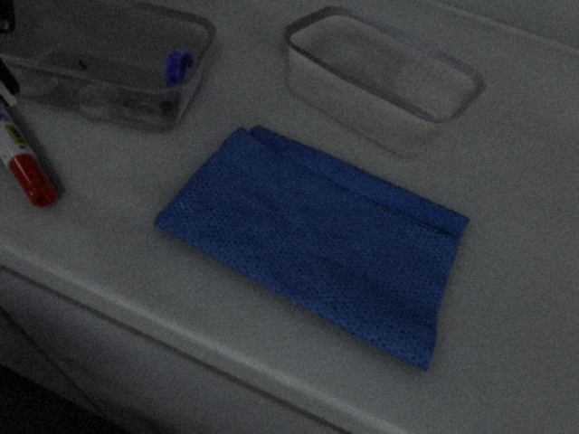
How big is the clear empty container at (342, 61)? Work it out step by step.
Physical size ≈ 17.0 cm
Endpoints: (282, 32), (454, 121)
Size in the image = sqrt((454 - 282)^2 + (121 - 32)^2) = 194 px
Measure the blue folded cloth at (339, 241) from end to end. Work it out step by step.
Physical size ≈ 19.1 cm
Endpoints: (197, 170), (443, 293)
Size in the image = sqrt((443 - 197)^2 + (293 - 170)^2) = 275 px
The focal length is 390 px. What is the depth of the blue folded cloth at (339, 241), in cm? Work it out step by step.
Depth = focal length * physical size / size in the image = 390 * 19.1 / 275 = 27.1 cm
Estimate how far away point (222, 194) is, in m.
0.28
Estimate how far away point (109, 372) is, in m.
0.43
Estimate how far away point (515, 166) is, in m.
0.37
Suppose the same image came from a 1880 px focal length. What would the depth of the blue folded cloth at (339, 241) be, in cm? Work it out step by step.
Depth = focal length * physical size / size in the image = 1880 * 19.1 / 275 = 130.6 cm
